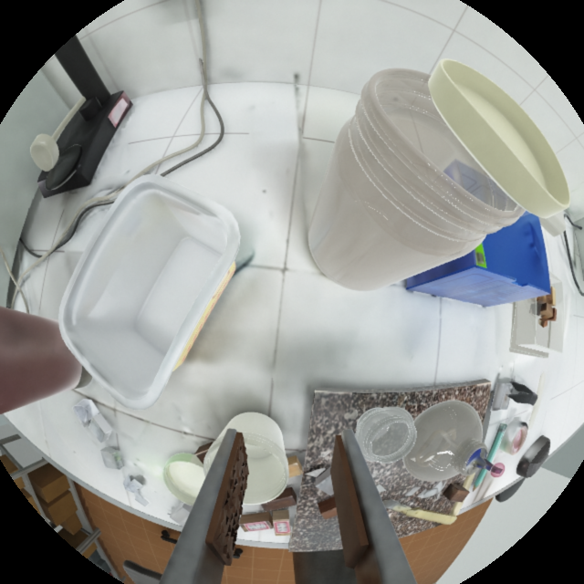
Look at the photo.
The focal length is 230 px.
Measured from the camera, the cream lid at [460, 93] is 4.0 cm away.
In the real scene, the black stand at [73, 150] and the round translucent flask at [448, 450] are separated by 51.1 cm, point to point.
The scene depth at point [345, 440] is 7.1 cm.
The distance between the camera and the black stand at [73, 150] comes out to 16.5 cm.
From the viewpoint of this photo, point [285, 496] is 14.8 cm away.
Of the pair the round translucent flask at [448, 450] and the margarine tub at [179, 248], the one farther out is the margarine tub.
The direct distance between point [67, 160] and the margarine tub at [179, 248] works out to 23.4 cm.
From the lens, point [95, 325] is about 12.9 cm away.
